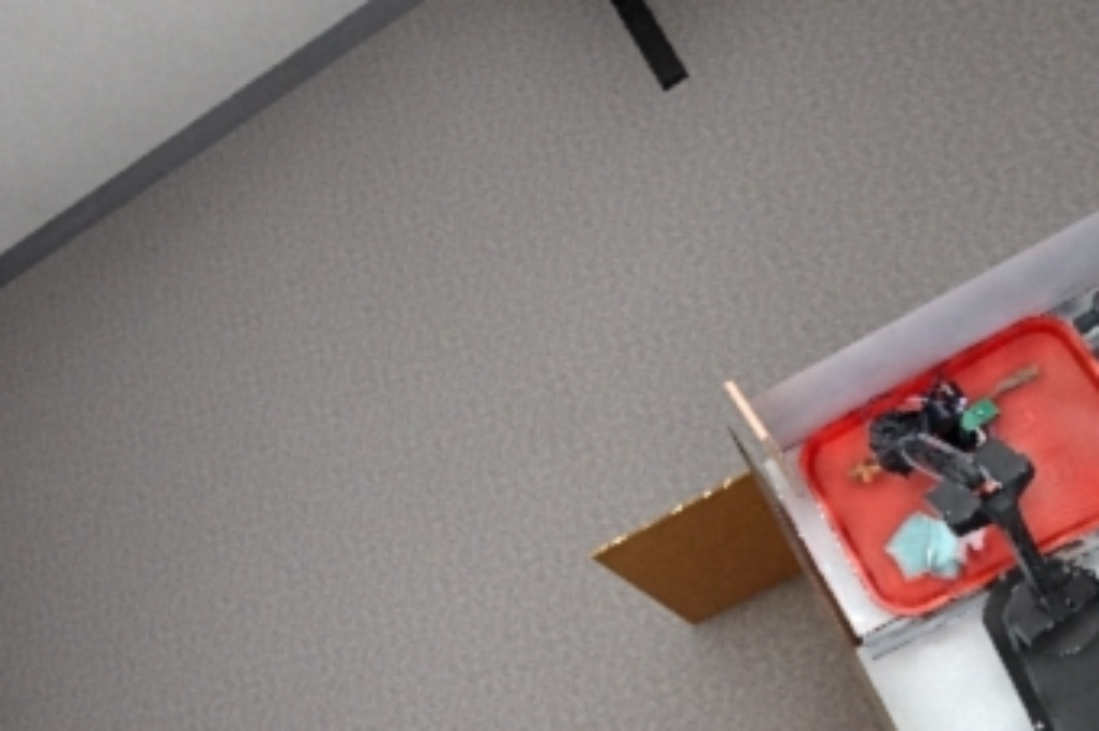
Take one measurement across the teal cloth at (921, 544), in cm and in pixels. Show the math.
Real size: about 9.2 cm
Endpoints: (905, 522), (946, 578)
Size in pixels = sqrt((946 - 905)^2 + (578 - 522)^2) = 69 px
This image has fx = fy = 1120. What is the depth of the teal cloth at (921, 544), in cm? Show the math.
Distance from the camera = focal length * real size / size in pixels = 1120 * 9.2 / 69 = 149.3 cm
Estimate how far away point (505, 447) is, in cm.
269.8
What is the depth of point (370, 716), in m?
2.637
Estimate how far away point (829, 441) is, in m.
1.629
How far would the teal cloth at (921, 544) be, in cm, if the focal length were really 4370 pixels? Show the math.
Distance from the camera = focal length * real size / size in pixels = 4370 * 9.2 / 69 = 582.7 cm
